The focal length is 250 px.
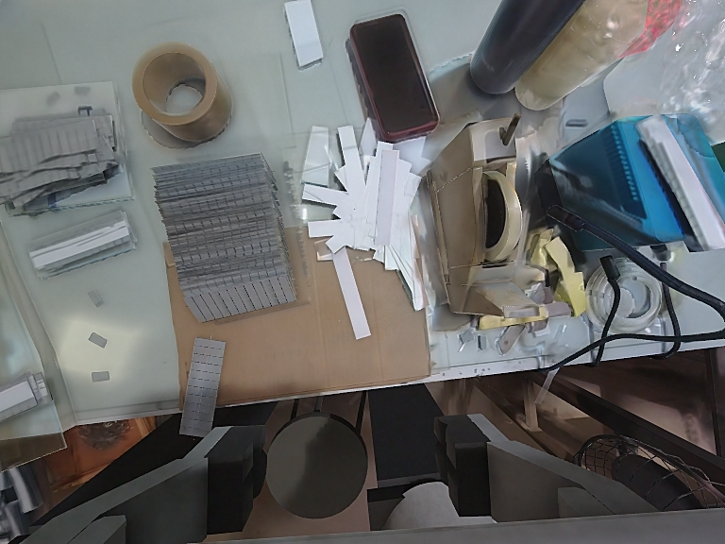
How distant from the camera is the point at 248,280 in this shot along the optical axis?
1.017 feet

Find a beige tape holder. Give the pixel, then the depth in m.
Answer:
(449, 207), 0.301 m

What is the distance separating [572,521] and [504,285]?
285 millimetres

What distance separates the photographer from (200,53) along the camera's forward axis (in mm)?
299

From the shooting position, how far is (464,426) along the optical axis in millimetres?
71

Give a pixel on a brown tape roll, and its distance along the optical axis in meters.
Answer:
(151, 76), 0.306 meters

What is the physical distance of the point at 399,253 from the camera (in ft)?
1.095

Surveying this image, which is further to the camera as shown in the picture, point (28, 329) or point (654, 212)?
point (28, 329)

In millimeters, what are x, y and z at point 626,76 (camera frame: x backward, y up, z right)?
(-321, 252, 341)

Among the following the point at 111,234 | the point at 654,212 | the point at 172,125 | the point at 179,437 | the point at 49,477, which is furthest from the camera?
the point at 49,477

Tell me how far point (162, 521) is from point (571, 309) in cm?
44.5

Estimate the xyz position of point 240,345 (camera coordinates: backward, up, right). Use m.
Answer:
(-0.331, -0.098, -0.163)

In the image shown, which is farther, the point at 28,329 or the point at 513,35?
the point at 28,329

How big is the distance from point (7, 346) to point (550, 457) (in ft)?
1.822

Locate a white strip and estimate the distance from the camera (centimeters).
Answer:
(689, 200), 25.6 centimeters

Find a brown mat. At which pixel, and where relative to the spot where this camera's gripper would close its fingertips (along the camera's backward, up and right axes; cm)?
(295, 348), offset (-25.3, -4.8, -8.6)

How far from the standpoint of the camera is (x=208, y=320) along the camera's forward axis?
1.068 feet

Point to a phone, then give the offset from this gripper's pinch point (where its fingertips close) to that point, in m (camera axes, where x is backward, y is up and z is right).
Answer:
(383, 59), offset (-0.247, 0.334, 0.031)

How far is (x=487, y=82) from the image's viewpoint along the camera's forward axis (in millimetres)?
331

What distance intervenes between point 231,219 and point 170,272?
11.9cm

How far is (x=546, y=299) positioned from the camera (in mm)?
345

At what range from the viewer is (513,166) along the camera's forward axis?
0.820ft
